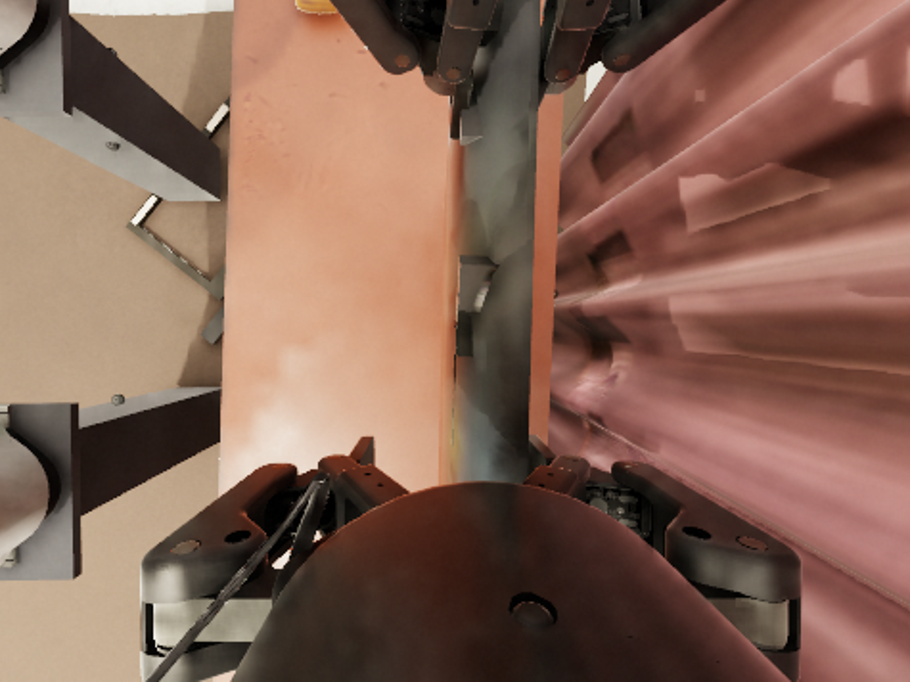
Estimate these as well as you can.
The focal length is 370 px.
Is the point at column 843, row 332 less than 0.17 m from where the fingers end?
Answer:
No.
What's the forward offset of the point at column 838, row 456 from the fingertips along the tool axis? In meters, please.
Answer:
0.023 m.
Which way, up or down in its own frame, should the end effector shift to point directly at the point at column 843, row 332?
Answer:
Up.
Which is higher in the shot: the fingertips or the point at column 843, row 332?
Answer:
The point at column 843, row 332.
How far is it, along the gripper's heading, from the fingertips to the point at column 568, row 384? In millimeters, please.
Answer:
359 mm.
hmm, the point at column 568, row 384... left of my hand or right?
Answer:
Right.
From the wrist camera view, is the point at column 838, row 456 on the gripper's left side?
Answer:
No.
